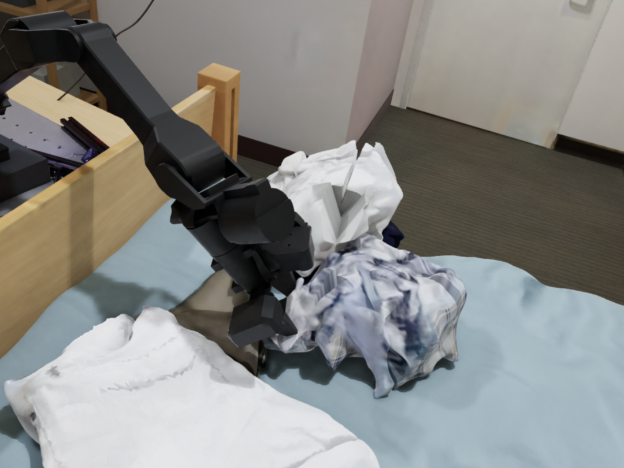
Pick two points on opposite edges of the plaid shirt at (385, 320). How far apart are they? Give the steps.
Actual size ≈ 25.3 cm
Edges: (297, 279), (458, 354)
Size in the image = √((458 − 297)² + (354 − 279)²) = 178 px
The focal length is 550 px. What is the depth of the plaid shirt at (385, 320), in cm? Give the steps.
Depth = focal length × actual size / size in the image = 550 × 25.3 / 178 = 78.2 cm
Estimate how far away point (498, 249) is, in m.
2.423
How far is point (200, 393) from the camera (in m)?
0.635
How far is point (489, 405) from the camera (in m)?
0.732
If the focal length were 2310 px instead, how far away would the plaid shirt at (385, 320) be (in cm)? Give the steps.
Depth = focal length × actual size / size in the image = 2310 × 25.3 / 178 = 328.3 cm
